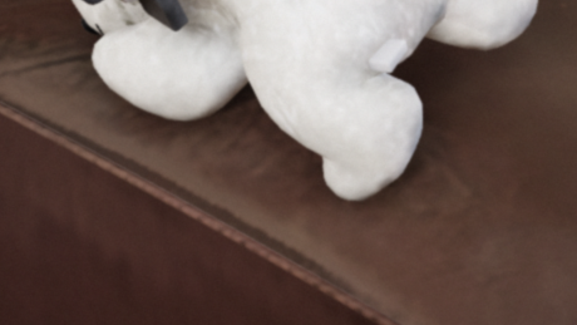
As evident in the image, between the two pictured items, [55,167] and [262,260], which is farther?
[55,167]

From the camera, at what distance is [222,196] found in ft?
2.876

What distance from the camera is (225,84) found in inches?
34.98

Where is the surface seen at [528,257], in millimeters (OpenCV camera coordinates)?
(94, 37, 846)

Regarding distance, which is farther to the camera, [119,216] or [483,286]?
[119,216]

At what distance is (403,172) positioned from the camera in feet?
2.883

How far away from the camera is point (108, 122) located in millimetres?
915

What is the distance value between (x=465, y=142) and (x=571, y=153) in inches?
1.74

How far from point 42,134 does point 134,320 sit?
0.088 meters

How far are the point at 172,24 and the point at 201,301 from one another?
0.384 feet

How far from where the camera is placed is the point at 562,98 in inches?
36.46

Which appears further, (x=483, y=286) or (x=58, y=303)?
(x=58, y=303)

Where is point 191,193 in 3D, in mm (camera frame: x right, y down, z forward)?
(-40, 13, 880)

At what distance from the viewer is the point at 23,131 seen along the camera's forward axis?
0.929 metres

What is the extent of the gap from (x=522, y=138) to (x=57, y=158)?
0.646 ft

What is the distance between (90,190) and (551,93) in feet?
0.660

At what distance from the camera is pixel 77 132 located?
0.915 metres

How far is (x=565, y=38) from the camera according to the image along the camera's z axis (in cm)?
96.8

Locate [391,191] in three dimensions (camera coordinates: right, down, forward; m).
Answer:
(0.042, 0.012, 0.871)

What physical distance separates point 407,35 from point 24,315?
233mm

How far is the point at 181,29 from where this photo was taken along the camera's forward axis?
88.8 cm
